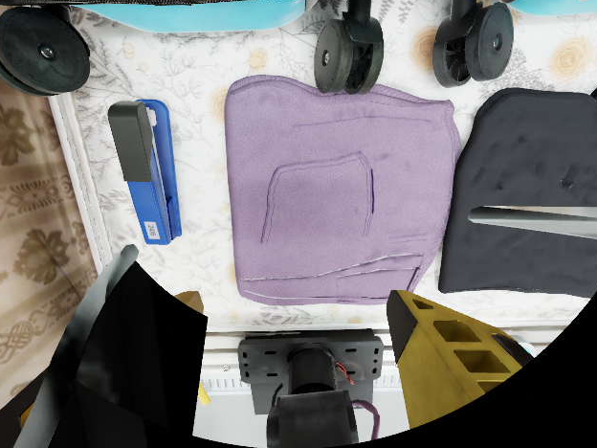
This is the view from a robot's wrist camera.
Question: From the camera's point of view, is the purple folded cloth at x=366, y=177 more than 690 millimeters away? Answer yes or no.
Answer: No.

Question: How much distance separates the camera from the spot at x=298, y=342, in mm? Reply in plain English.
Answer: 373 millimeters.

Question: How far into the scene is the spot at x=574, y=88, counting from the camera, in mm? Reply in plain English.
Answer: About 297 millimeters from the camera.

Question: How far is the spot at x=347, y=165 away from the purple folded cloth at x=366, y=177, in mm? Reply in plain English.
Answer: Around 27 millimeters.

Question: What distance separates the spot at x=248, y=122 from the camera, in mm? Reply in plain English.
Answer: 293 millimeters.

